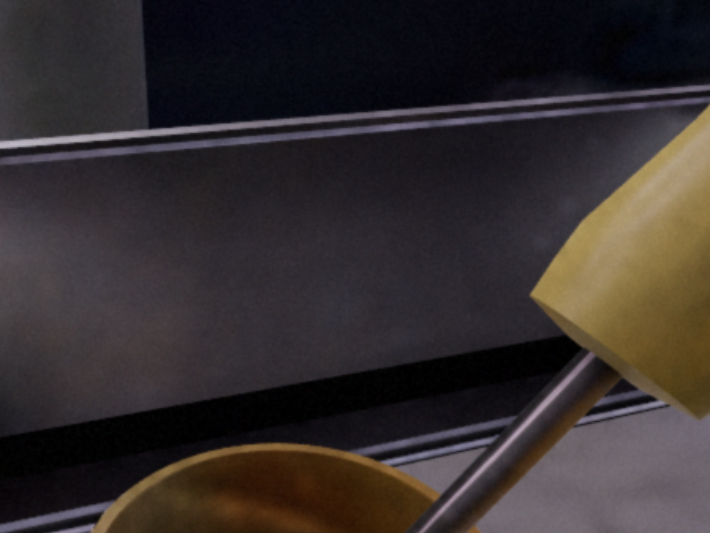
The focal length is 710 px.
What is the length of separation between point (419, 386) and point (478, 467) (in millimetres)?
150

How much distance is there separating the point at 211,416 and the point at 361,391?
0.161 ft

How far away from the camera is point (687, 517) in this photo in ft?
0.56

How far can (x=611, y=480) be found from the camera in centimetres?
18.2

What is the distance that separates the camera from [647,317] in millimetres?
74

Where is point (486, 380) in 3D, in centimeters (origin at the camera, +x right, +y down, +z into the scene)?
(4.0, 3.9, 24.6)

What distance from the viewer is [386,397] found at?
229mm

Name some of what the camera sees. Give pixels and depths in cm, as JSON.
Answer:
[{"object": "tape roll", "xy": [353, 497], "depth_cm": 14.0}, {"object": "yellow screwdriver", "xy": [690, 241], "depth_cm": 7.4}]

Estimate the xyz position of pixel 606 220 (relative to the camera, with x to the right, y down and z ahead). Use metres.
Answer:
(0.024, -0.004, 0.080)

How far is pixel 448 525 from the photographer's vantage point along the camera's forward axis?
84mm

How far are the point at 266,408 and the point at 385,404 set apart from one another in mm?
41

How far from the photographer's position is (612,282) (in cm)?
7.6

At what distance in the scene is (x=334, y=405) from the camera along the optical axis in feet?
0.72

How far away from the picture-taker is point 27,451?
175mm
